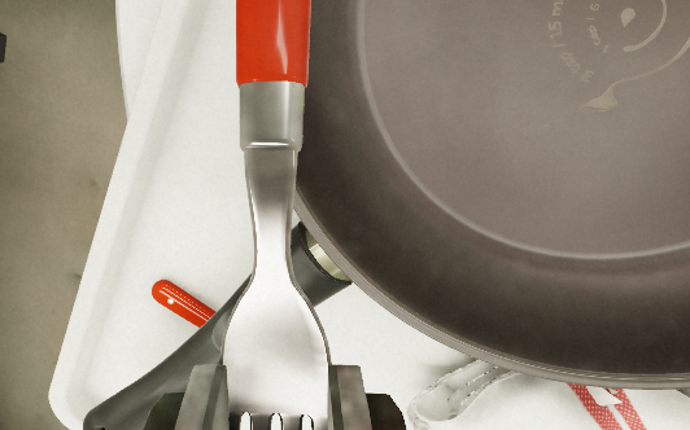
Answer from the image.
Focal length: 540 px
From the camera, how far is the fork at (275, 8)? 10.4 cm
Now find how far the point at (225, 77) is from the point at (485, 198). 15.4 cm
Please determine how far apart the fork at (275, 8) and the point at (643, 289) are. 24.8 cm
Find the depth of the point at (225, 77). 29.3 cm
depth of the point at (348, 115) 27.8 cm
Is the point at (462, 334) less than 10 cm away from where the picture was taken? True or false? False
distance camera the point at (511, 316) 27.5 cm
